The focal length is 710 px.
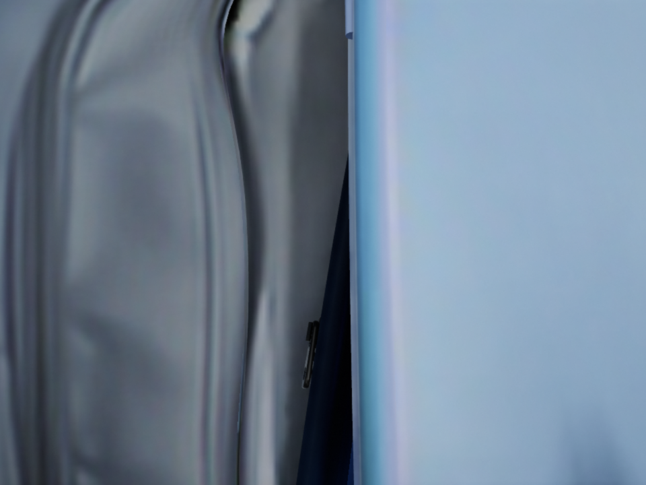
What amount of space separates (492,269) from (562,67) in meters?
0.039

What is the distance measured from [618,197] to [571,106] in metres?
0.018

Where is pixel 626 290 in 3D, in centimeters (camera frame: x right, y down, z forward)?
(5.0, 0.8, 11.9)

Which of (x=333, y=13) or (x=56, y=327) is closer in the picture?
(x=56, y=327)

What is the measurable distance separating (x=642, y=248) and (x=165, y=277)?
10.3 cm

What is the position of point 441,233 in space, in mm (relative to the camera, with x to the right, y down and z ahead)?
(19, -1, 117)

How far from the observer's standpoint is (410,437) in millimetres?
109

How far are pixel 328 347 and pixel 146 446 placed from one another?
4.9 centimetres

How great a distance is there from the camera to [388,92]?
0.400 ft

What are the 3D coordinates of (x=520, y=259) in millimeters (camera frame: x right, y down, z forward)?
(32, 3, 118)

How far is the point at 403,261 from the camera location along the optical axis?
0.116m

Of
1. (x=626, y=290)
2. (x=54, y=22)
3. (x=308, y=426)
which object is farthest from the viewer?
(x=54, y=22)

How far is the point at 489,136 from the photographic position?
4.81 inches

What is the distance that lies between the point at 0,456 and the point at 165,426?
36 mm

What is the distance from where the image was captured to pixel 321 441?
142mm

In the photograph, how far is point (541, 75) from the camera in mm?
126

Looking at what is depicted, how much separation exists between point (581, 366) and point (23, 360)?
11.8 cm

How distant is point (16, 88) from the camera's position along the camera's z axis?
17.2 centimetres

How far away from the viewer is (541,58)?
0.416 feet

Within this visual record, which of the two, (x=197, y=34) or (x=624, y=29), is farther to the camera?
(x=197, y=34)

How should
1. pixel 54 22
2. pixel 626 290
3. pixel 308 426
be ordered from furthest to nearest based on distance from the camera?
pixel 54 22, pixel 308 426, pixel 626 290

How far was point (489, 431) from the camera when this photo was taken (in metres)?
0.111

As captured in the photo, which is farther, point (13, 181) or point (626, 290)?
point (13, 181)
